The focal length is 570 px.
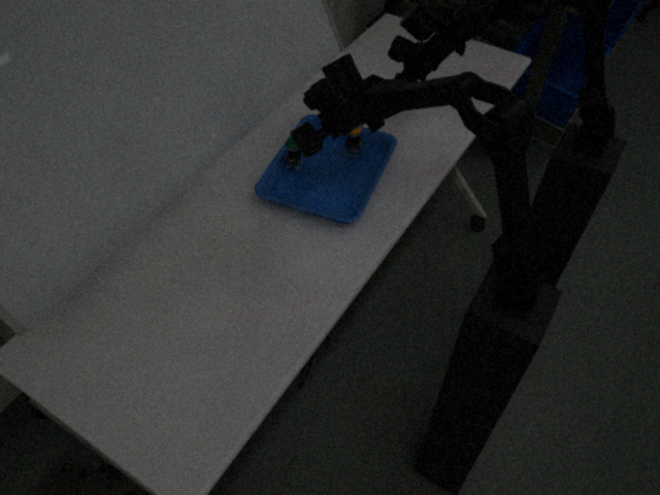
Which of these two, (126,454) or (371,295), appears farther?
(371,295)

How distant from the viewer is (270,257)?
4.172 feet

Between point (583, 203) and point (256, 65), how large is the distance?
0.920 m

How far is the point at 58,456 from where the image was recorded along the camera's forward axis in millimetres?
1760

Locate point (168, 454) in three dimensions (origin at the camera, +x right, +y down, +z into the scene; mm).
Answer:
(-282, 361, 990)

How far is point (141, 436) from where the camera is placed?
101.1 centimetres

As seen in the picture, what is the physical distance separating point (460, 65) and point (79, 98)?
111.7 cm

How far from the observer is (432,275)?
2201 millimetres

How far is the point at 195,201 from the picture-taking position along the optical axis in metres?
1.384

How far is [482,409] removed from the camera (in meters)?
1.259

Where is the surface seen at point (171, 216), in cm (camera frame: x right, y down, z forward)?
(-37.8, -7.5, 135.3)

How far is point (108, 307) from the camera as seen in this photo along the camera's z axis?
1186mm

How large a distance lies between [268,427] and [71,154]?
3.459 ft

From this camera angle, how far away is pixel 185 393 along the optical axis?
1063mm

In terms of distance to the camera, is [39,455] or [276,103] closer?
[276,103]

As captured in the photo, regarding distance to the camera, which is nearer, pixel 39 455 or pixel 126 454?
pixel 126 454

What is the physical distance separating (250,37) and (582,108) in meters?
0.857
